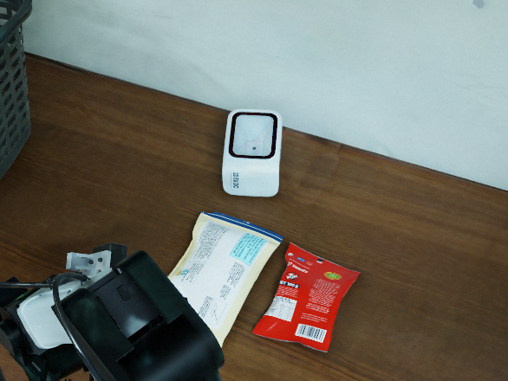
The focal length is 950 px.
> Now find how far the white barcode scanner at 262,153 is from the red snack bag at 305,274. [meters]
Approximately 0.25m.
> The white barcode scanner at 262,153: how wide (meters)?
Approximately 0.09m.
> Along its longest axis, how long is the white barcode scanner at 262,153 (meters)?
Approximately 0.14m.
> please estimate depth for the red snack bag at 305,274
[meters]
Approximately 1.34m.
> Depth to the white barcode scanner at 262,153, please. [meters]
Approximately 1.51m.
